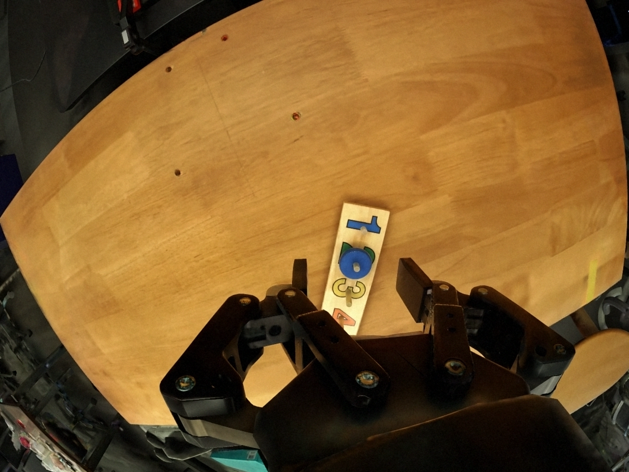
[INFO] point column 555, row 386 z-depth: 7.4 cm
[INFO] the blue ring at column 364, row 257 depth: 32.4 cm
[INFO] distance from point column 555, row 386 to point column 433, row 220: 27.1 cm
[INFO] measured depth of point column 411, row 1: 24.4 cm
[INFO] point column 354, row 96 depth (from camera): 28.8 cm
[INFO] Distance (the blue ring at column 364, row 257, point column 274, row 220): 11.3 cm
[INFO] camera-to-point column 433, row 220 distance: 32.8 cm
[INFO] 3D dist point column 151, row 102 to point column 354, row 96: 24.8 cm
